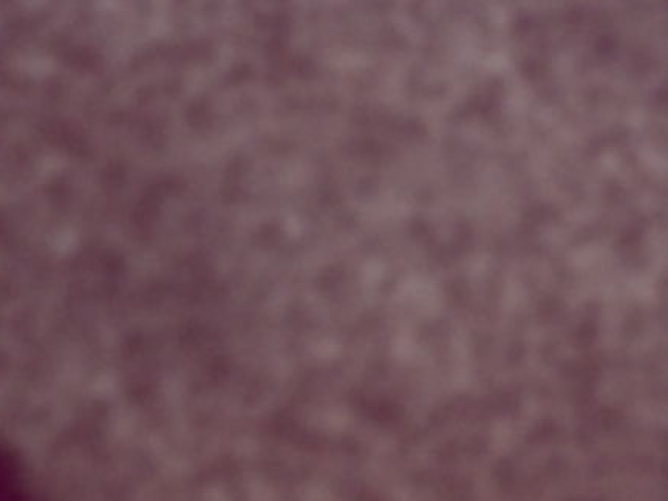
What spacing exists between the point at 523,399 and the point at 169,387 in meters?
0.13

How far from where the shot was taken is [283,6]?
17.80 inches

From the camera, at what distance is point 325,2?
17.82 inches

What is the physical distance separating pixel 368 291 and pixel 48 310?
11.8 centimetres

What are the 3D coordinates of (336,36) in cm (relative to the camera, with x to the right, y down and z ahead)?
(0.1, -8.2, 45.0)

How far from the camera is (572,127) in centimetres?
44.5

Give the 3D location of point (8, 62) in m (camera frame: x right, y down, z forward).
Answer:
(-0.125, -0.072, 0.447)

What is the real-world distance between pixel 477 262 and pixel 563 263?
0.03 meters

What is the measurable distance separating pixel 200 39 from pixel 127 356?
124 mm

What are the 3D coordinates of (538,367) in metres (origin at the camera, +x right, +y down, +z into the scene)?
(0.075, 0.043, 0.428)

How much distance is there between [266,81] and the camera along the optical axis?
44.7cm

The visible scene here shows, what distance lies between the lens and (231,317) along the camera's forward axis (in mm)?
430

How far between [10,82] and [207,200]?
0.09m

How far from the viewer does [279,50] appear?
1.473 feet

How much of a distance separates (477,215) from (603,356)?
0.229ft

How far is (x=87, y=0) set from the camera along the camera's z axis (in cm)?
45.2

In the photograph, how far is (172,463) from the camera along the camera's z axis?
1.381ft

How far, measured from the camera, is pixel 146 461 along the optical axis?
0.42 m
